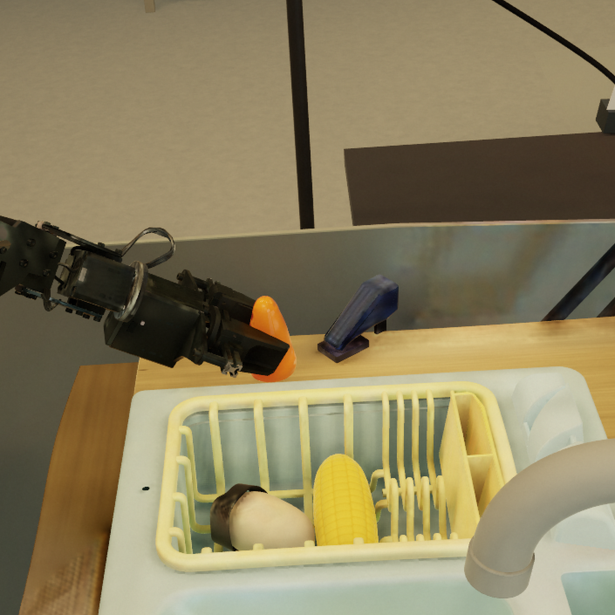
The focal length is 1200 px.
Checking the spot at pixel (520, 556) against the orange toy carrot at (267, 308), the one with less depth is the spot at pixel (520, 556).
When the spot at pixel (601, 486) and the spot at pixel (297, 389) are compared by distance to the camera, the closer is the spot at pixel (601, 486).
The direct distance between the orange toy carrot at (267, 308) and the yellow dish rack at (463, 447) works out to 186 millimetres.
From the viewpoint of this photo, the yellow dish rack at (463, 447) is 635 millimetres away.
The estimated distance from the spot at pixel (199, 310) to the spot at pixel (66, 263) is 90 millimetres.
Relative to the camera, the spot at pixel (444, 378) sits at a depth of 699 millimetres.
